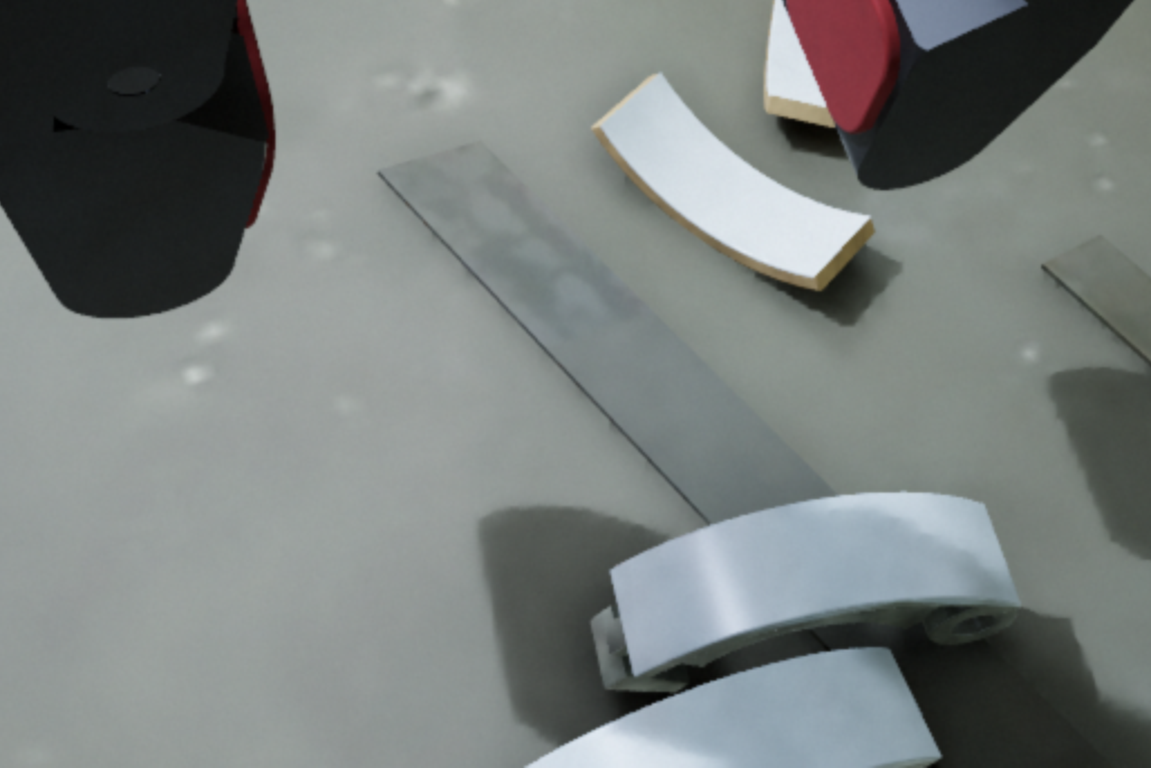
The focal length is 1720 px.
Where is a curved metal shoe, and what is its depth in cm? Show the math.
Location: (881, 583)
Edges: (591, 621), (1000, 552)
Size in the image = √((1000 - 591)² + (621 - 552)²) = 415 px
True size ≈ 7.5 cm
Distance = focal length × true size / size in the image = 1720 × 7.5 / 415 = 31.1 cm
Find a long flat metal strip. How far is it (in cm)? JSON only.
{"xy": [663, 386], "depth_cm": 35.5}
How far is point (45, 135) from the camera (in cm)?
20.3
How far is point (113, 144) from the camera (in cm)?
21.2
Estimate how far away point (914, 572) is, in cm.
29.6
